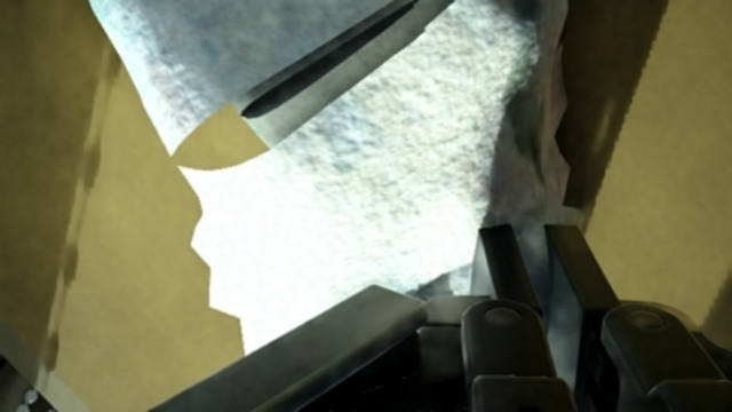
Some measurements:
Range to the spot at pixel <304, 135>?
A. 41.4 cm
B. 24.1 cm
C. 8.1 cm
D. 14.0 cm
D
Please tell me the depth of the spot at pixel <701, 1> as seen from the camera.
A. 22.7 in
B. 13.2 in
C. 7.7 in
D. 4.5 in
C
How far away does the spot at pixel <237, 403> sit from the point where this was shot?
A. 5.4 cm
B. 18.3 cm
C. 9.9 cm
C
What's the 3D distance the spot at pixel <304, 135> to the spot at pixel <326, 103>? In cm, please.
1.1 cm
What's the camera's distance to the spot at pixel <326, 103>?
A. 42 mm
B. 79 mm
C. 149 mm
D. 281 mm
C
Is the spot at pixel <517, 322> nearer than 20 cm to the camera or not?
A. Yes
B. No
A
